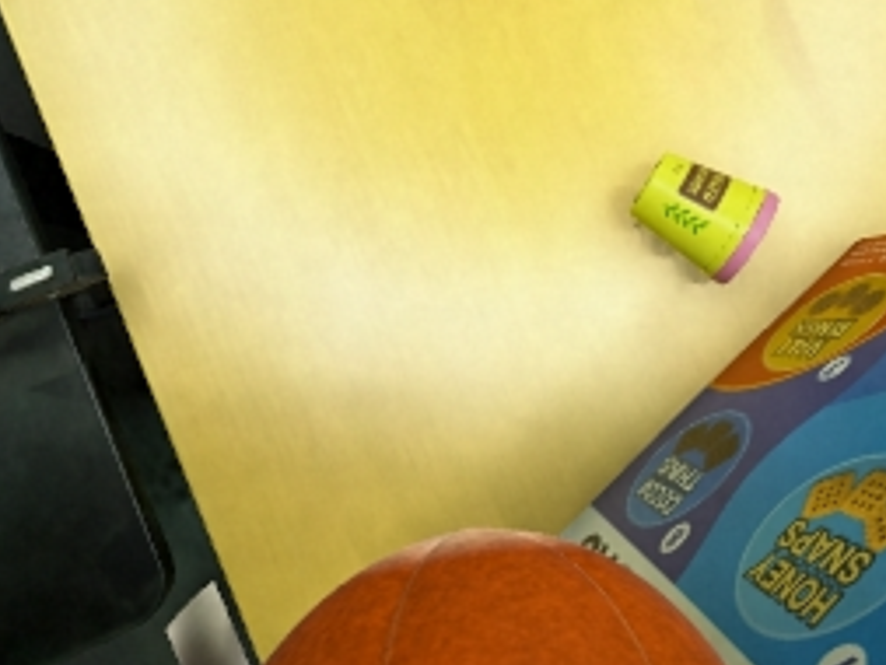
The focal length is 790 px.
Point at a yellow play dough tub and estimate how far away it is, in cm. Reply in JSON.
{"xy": [709, 225], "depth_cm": 36.4}
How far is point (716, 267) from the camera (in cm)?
37.0
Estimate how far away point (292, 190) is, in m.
0.396
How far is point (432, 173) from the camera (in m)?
0.402
